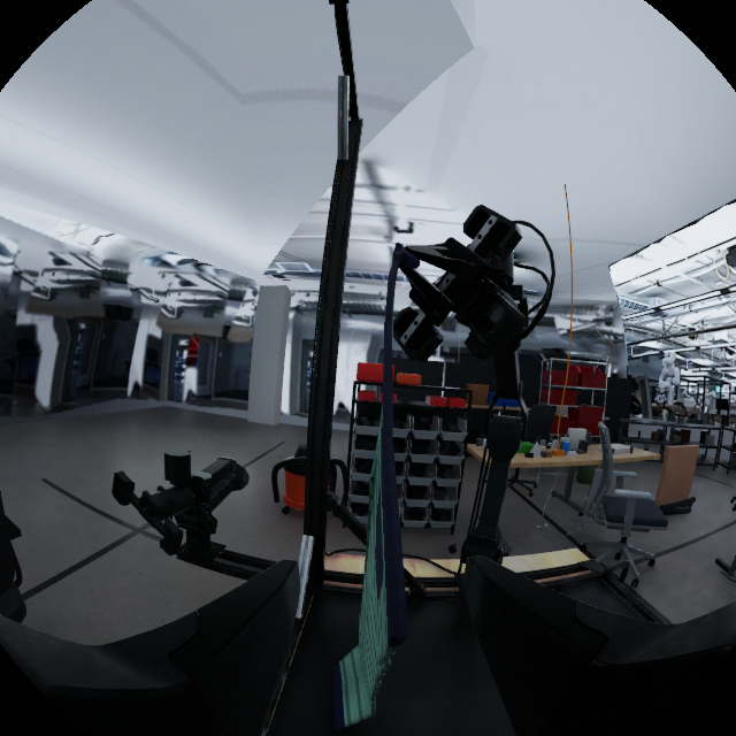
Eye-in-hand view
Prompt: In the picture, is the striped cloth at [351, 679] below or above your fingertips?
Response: below

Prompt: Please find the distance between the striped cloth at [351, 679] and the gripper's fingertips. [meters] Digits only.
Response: 0.424

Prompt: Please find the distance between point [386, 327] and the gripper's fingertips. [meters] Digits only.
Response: 0.125

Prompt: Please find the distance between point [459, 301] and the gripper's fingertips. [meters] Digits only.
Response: 0.315

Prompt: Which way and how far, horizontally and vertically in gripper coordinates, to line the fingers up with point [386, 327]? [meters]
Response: right 0.006 / up 0.081

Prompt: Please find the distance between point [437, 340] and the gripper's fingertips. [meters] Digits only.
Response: 0.290

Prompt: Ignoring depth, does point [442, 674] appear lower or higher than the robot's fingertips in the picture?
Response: lower

